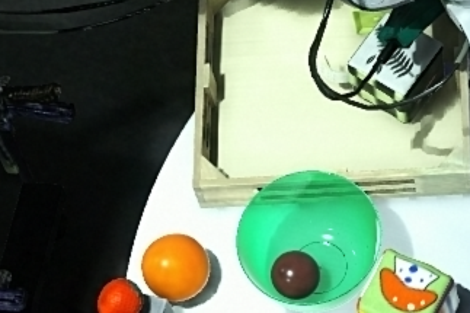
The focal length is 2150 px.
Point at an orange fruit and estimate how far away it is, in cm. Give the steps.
Pixel: (179, 259)
Opposite edges: (152, 243), (200, 291)
Span in the image = sqrt((200 - 152)**2 + (291 - 243)**2) = 68 px
Real span ~ 7.1 cm
Depth = focal length * real span / span in the image = 2150 * 7.1 / 68 = 224.5 cm
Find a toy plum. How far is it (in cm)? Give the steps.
Pixel: (301, 274)
Opposite edges: (270, 275), (319, 275)
Span in the image = 319 - 270 = 49 px
Real span ~ 5.1 cm
Depth = focal length * real span / span in the image = 2150 * 5.1 / 49 = 223.8 cm
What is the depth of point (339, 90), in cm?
240.0
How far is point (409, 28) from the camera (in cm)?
221.3
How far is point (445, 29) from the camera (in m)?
2.428
